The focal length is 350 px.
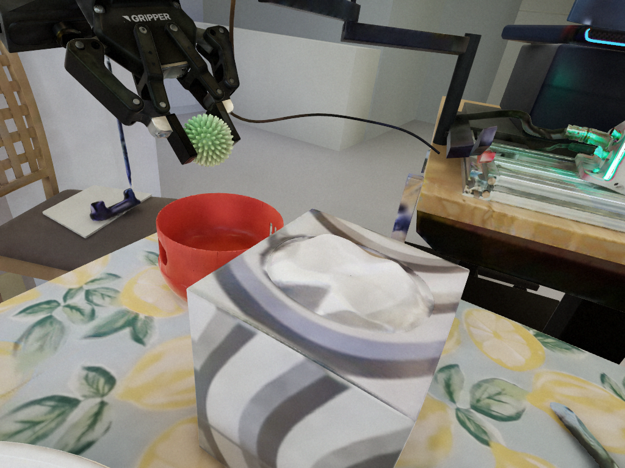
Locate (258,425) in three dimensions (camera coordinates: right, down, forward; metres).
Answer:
(-0.027, 0.097, 0.177)

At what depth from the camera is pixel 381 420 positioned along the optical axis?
127mm

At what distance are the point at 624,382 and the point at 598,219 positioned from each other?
0.232 metres

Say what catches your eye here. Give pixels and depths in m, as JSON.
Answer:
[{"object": "steel spoon", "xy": [599, 451], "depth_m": 0.248}, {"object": "striped tissue box", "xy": [375, 325], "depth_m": 0.153}, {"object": "green spiky ball", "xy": [211, 148], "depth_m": 0.288}]

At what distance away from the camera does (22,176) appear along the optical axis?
1036 millimetres

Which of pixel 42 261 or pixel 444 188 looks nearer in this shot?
pixel 444 188

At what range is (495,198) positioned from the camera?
496 mm

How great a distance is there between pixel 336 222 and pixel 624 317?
51.7 cm

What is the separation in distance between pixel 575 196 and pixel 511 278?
1347 millimetres

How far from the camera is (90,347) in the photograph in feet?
0.915

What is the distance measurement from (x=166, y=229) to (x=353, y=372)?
0.933 ft

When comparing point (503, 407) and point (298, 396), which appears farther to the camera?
point (503, 407)

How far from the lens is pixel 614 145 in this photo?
511 mm

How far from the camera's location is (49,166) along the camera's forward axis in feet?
3.651

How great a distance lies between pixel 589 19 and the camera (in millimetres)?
632

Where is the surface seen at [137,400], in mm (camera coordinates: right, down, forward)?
(-123, 117, 246)

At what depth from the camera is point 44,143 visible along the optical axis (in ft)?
3.554

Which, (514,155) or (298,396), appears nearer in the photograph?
(298,396)
